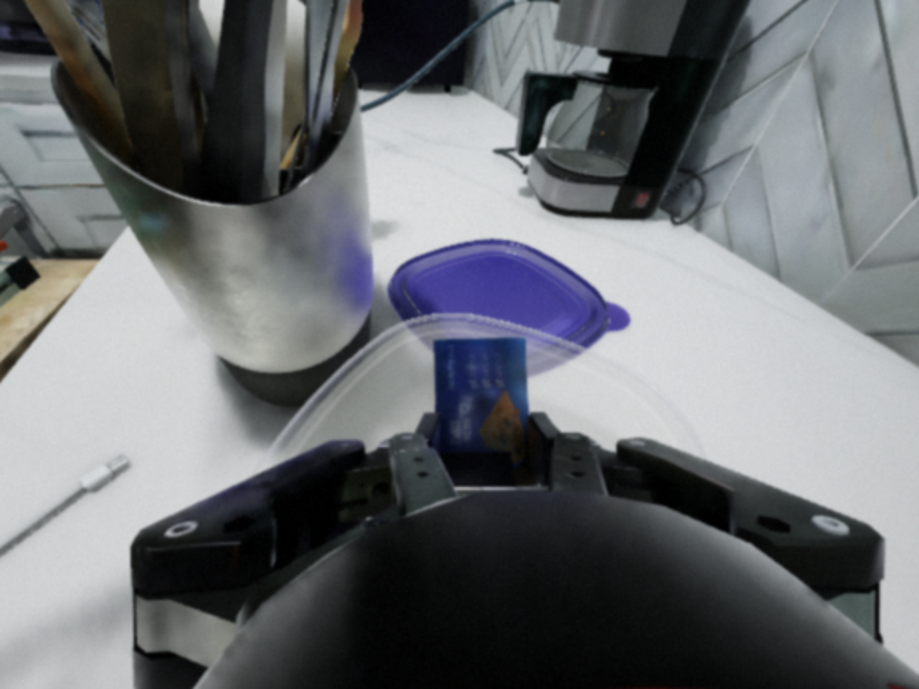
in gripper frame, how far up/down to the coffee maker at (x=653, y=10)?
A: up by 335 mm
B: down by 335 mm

A: up by 335 mm

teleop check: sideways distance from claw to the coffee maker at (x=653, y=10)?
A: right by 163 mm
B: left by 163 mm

A: right by 163 mm

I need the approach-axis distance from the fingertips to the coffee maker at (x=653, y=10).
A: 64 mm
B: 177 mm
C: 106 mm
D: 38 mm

B: 177 mm

